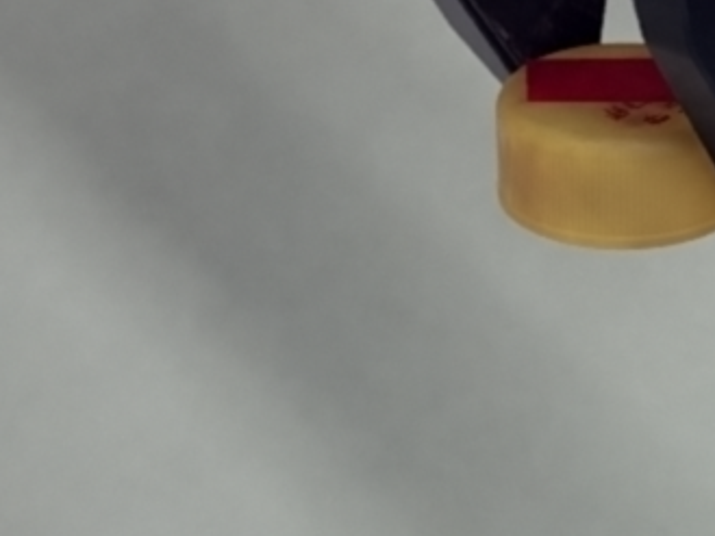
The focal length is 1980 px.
Q1. distance camera the yellow bottle cap near (x=609, y=103)
A1. 215 mm.

Q2. How far does the camera sit from the spot at (x=53, y=441)?
A2. 324 mm.

Q3. What's the straight distance from the spot at (x=574, y=213) over to the yellow bottle cap near (x=609, y=103)?
A3. 13 mm.

